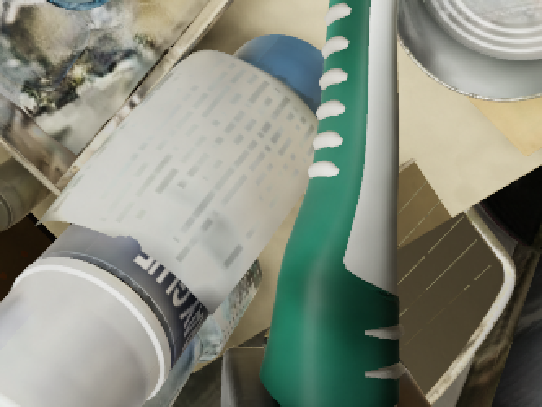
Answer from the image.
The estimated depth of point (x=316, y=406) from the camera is 13.9 centimetres.
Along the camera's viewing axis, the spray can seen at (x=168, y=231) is 36.5 centimetres out.
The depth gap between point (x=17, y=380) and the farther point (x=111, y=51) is 21.5 centimetres.
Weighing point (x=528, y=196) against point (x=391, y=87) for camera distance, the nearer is point (x=391, y=87).
